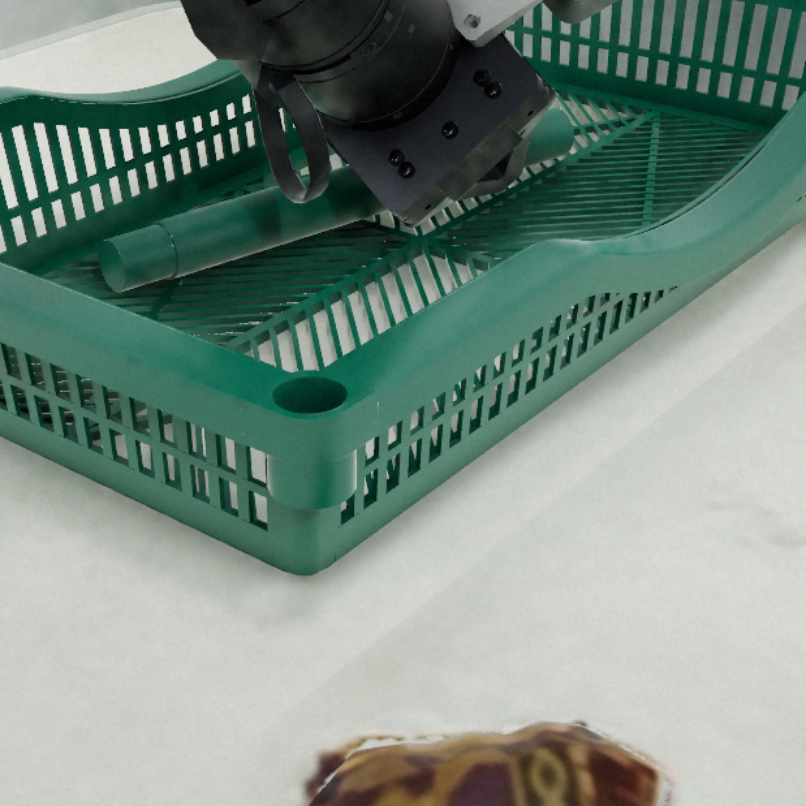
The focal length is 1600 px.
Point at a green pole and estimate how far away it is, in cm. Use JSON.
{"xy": [180, 250], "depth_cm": 54.1}
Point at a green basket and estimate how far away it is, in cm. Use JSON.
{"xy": [585, 228], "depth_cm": 59.2}
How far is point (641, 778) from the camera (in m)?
0.33
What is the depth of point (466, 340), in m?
0.38
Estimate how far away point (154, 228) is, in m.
0.54
